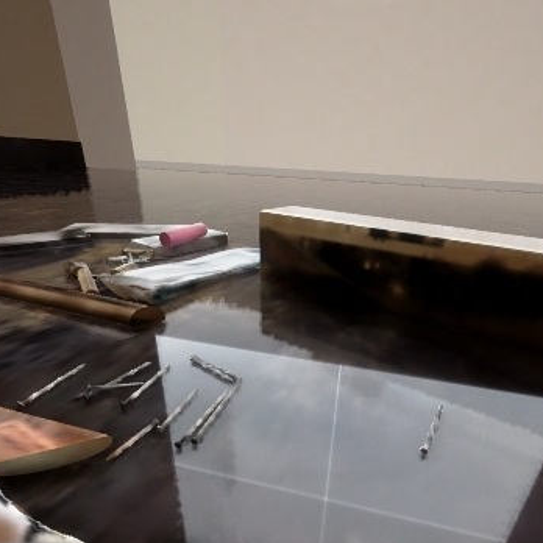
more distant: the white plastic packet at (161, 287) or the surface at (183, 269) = surface at (183, 269)
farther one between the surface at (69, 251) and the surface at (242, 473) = surface at (69, 251)
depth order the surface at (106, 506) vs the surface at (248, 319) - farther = surface at (248, 319)
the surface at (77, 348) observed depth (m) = 0.170
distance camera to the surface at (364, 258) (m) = 0.215
